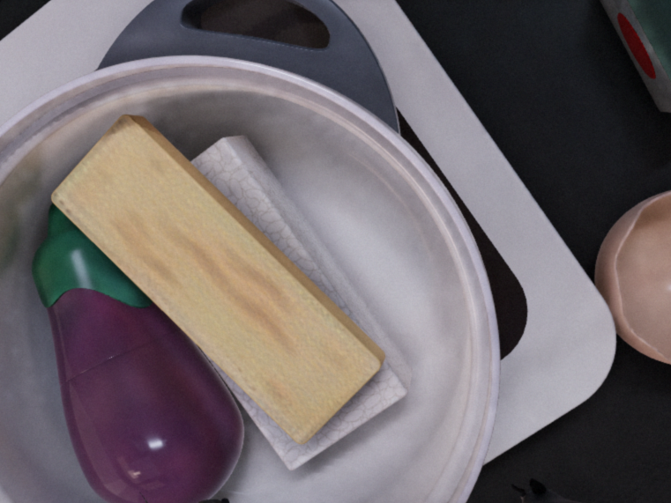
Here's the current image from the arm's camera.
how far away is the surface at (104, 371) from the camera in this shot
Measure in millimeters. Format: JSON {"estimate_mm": 223}
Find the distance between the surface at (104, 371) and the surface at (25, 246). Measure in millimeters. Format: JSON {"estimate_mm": 39}
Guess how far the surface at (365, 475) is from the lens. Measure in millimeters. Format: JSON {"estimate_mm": 251}
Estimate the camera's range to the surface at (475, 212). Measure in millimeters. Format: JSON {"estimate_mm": 245}
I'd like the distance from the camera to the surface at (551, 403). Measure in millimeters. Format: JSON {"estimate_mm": 250}
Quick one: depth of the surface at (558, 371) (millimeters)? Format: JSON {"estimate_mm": 248}
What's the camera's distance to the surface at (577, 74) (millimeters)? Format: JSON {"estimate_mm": 269}
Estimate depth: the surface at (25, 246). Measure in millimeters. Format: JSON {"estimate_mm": 241}
